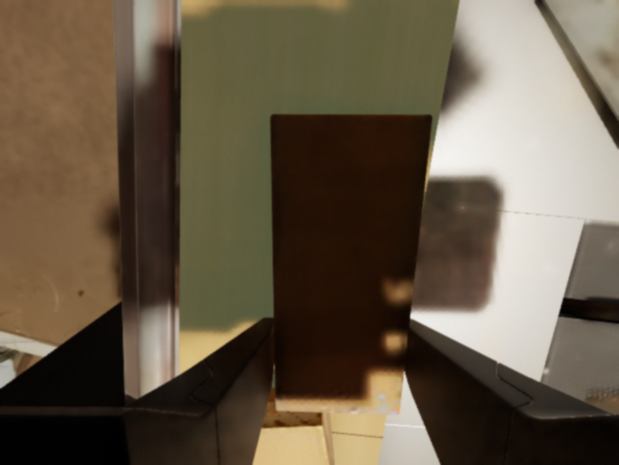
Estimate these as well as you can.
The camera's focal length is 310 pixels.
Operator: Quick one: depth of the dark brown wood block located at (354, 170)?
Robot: 3.4 inches
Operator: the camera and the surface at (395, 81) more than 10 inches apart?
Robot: no
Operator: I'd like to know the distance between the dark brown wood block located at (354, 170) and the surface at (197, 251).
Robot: 3.1 inches
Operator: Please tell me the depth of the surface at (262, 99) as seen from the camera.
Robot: 4.7 inches
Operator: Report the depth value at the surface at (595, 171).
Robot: 5.5 inches
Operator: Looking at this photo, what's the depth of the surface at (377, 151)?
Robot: 3.3 inches
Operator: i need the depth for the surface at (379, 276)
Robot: 3.6 inches
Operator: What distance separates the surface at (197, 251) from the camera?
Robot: 5.2 inches
